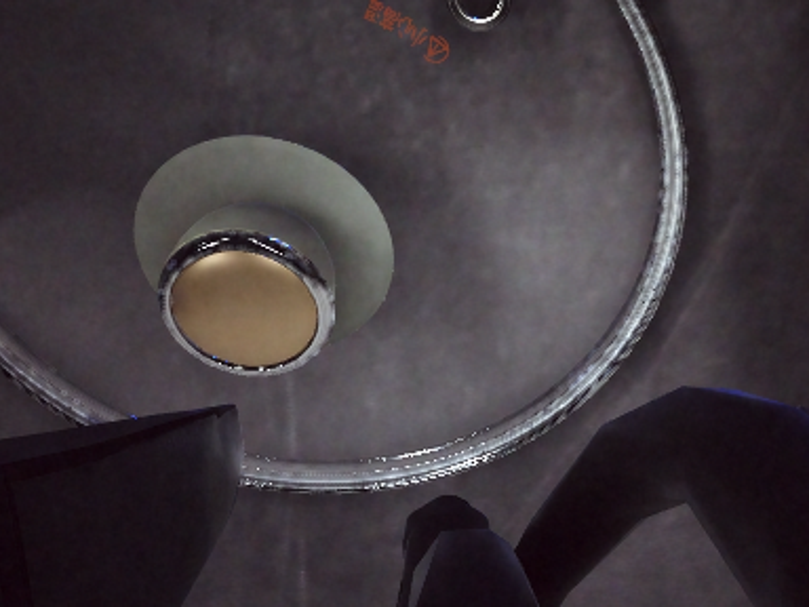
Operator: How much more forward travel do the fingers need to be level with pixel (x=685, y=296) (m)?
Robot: 0.157 m.
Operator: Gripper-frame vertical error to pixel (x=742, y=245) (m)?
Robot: Down by 0.013 m.
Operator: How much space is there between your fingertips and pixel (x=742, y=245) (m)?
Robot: 0.170 m.
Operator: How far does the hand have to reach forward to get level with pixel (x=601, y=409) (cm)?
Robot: 17.0 cm.
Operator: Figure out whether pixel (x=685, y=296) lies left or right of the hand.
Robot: Right.
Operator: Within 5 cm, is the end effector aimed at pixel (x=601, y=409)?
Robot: No.
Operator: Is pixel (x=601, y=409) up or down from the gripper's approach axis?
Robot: Down.
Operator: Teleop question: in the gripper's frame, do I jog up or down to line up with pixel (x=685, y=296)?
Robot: Down.
